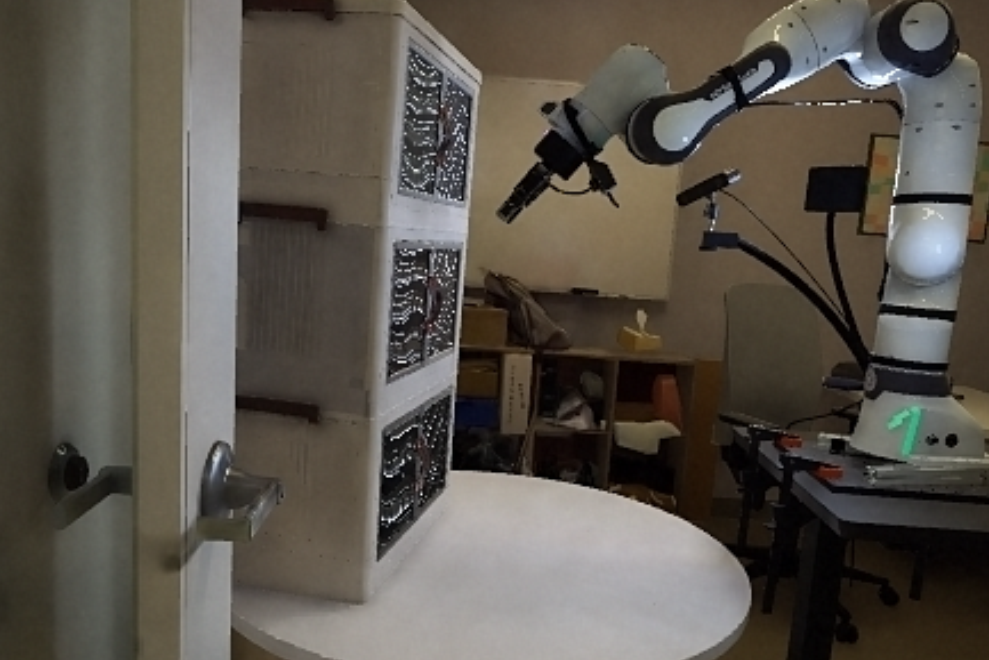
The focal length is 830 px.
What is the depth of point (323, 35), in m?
1.072
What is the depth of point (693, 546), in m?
1.515
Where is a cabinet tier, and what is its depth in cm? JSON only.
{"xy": [373, 69], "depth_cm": 106.5}
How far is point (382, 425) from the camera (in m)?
1.176
